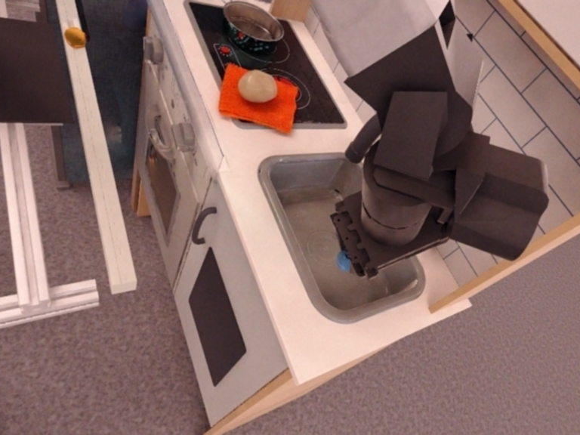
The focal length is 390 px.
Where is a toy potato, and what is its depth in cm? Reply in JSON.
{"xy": [263, 83], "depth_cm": 53.4}
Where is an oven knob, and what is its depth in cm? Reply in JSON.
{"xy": [188, 143], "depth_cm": 54.0}
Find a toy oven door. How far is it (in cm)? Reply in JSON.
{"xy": [175, 229], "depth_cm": 69.3}
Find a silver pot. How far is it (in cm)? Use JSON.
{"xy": [244, 24], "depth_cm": 65.6}
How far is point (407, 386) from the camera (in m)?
1.15
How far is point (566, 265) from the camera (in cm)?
192.8
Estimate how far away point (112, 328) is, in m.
0.89
